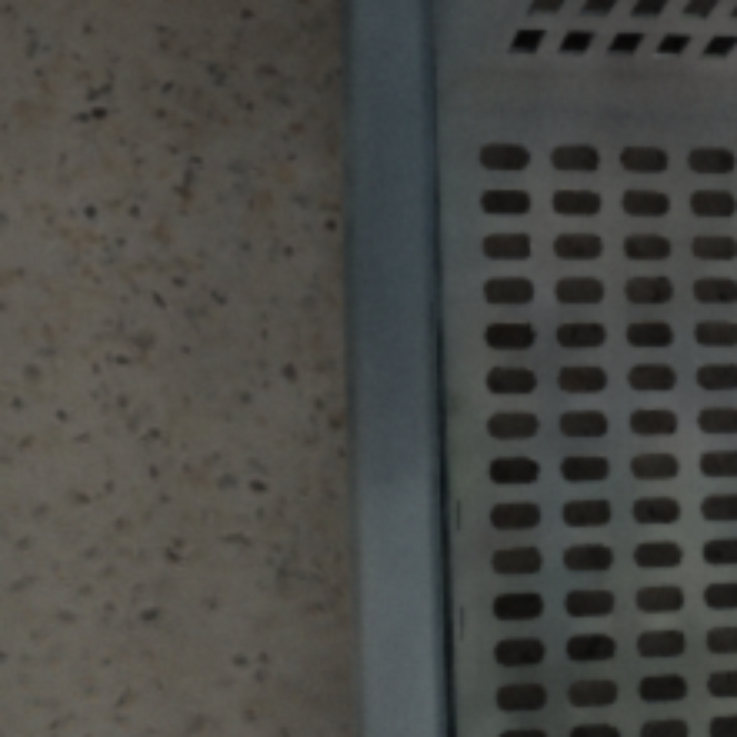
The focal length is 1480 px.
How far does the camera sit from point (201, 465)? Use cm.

30.3 cm

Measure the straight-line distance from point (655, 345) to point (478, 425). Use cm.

4.7 cm

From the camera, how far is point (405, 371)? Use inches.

8.0 in

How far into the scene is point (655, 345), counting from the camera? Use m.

0.326 m

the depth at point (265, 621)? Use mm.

302 mm

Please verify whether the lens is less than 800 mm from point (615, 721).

yes

